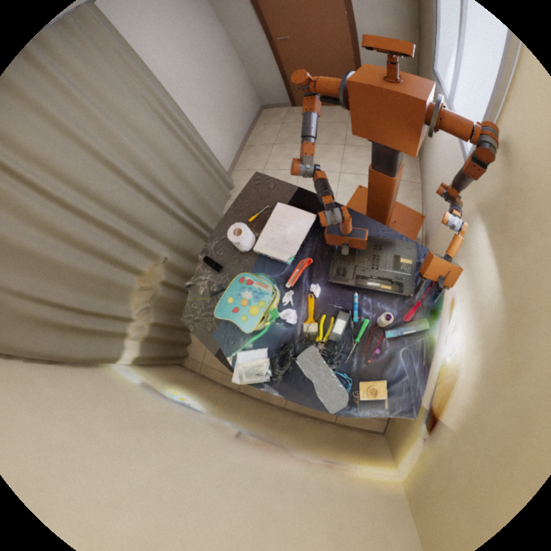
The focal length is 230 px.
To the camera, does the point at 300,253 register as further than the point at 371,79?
Yes

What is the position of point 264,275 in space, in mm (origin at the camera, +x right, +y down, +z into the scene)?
(-51, 2, 1066)

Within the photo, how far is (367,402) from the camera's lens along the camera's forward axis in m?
0.816

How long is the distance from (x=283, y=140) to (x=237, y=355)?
2325 mm

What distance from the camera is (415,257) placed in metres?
0.889

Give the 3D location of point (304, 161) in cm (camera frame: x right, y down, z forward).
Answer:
(11.5, -45.0, 84.9)

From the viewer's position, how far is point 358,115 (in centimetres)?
67.5

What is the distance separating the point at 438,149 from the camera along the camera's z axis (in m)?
1.183

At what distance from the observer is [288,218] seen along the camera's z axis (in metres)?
1.129

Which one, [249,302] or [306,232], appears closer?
[249,302]

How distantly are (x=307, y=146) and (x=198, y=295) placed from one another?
2.964 feet

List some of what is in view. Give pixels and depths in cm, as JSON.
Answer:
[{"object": "laptop battery", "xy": [411, 326], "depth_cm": 83.3}, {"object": "colourful lunch bag", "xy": [247, 298], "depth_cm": 95.7}, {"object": "black laptop", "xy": [394, 276], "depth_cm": 89.0}, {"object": "flat grey slab", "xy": [329, 380], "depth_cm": 87.5}, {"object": "spiral notebook", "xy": [296, 225], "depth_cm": 110.9}, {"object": "white box", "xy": [247, 356], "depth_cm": 100.8}]

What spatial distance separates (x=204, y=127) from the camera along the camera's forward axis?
184.1 centimetres

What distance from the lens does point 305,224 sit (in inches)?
43.29

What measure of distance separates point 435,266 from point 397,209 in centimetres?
97.4

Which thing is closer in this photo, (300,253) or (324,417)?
(300,253)

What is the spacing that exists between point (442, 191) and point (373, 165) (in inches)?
13.29

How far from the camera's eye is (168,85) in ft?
4.262
